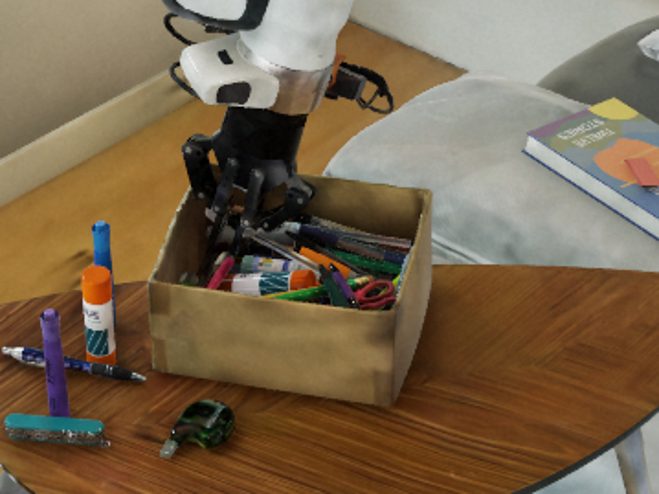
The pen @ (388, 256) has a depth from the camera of 2.19 m.
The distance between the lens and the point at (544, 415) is 2.09 m.
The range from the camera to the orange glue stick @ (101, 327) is 2.10 m.
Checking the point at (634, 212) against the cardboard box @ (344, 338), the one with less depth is the cardboard box @ (344, 338).
